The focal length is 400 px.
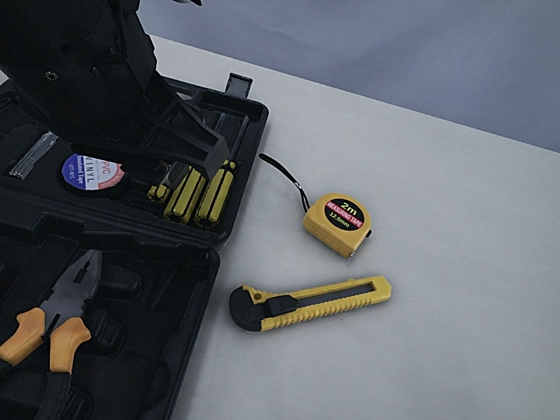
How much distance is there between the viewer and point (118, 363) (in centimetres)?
26.3

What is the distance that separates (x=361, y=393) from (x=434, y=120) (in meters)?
0.416

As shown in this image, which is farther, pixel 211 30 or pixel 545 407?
pixel 211 30

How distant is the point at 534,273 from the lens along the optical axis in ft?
1.369

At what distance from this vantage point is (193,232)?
0.329 m

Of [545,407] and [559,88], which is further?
[559,88]

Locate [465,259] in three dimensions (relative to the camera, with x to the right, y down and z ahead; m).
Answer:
(0.188, 0.051, 0.409)

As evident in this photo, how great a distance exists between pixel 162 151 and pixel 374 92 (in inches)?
28.61

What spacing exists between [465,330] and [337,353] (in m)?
0.125

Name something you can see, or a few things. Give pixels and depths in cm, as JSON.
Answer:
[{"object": "yellow tape measure", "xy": [339, 231], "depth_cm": 36.7}, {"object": "yellow utility knife", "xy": [323, 301], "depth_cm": 33.3}]

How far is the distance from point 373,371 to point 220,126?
0.281m

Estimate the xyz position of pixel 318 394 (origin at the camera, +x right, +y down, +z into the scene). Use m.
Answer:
(0.028, 0.135, 0.290)

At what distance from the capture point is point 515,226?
45.9 centimetres

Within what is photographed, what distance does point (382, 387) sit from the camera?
0.304m

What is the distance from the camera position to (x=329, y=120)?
1.703 ft

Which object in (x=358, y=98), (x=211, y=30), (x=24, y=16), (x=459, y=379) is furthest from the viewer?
(x=211, y=30)

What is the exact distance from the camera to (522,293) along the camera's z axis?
0.396 m

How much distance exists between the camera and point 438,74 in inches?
31.14
